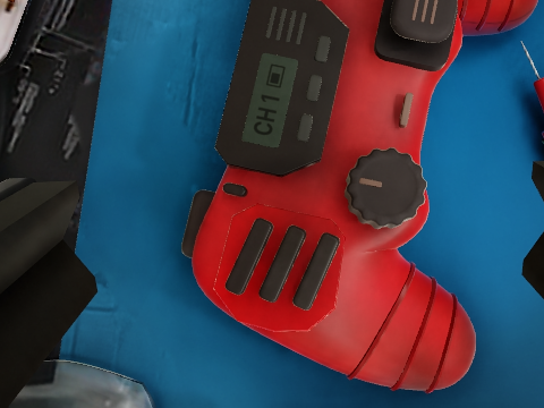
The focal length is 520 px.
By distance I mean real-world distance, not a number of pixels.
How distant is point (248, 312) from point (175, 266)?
2.15 inches

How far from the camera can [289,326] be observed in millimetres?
143

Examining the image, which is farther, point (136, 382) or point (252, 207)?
point (136, 382)

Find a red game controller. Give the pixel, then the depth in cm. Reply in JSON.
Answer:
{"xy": [296, 183], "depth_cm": 14.9}

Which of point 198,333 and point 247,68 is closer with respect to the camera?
point 247,68

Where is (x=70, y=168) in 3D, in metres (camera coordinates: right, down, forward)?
(-0.073, -0.013, 0.194)

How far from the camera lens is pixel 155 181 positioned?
193mm

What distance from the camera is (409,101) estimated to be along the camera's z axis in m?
0.148

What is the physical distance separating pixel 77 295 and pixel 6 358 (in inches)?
0.80

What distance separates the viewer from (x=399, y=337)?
0.507 feet

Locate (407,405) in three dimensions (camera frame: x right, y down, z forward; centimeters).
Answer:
(5.0, 7.4, 18.8)

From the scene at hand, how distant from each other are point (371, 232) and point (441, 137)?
0.238 feet

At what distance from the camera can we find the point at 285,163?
0.148 m

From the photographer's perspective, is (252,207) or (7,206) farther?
(252,207)

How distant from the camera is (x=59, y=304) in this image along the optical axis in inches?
3.38

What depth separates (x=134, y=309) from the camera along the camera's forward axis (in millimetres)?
188

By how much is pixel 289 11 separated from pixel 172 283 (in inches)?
3.99

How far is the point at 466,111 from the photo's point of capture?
0.199 metres
